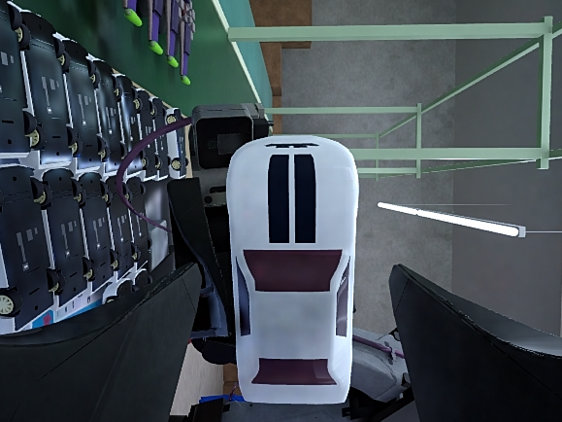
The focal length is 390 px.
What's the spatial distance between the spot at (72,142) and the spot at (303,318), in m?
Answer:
0.311m
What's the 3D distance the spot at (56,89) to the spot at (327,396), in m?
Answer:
0.336m
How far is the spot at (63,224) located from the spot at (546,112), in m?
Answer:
1.614m
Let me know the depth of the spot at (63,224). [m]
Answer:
0.357m
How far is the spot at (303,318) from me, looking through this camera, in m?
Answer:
0.154m
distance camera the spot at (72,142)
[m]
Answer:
0.363m
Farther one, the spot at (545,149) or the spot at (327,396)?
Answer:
The spot at (545,149)
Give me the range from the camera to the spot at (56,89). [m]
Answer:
0.344m
